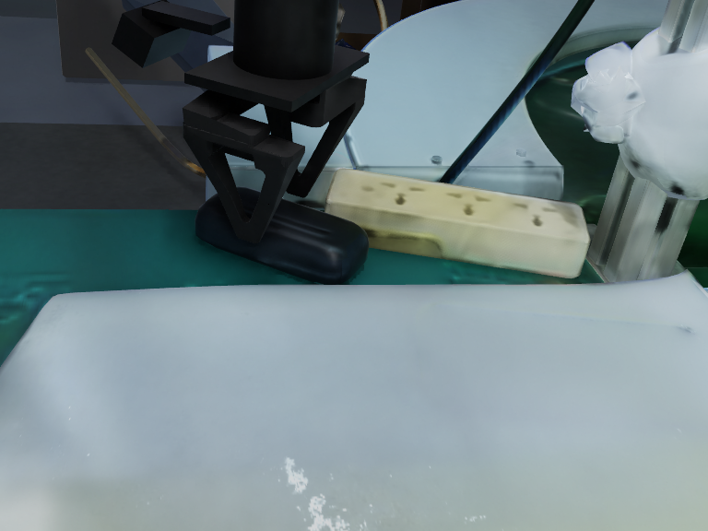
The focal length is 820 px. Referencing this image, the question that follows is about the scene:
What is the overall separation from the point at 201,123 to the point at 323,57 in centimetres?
7.6

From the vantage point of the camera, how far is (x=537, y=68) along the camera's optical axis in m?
0.533

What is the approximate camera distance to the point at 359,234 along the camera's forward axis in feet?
1.640

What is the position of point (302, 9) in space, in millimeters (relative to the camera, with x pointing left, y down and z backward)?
(27, -133, -426)

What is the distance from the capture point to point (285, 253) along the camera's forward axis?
48.9cm

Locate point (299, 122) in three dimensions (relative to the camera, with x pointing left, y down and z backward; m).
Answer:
(0.031, -0.081, -0.464)

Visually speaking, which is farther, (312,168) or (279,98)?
(312,168)

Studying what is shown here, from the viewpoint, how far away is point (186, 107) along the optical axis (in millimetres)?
444

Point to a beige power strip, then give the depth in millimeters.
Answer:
[453,227], 520 millimeters

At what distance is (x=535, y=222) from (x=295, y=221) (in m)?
0.155

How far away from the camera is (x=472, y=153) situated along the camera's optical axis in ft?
1.849

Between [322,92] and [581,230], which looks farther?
[581,230]

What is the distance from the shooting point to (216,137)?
0.441 metres

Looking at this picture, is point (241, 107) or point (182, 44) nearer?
point (241, 107)

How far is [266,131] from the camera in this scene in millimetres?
445

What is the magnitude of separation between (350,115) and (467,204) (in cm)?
9.8

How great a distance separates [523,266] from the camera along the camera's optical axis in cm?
53.0

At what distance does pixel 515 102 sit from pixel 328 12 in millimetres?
164
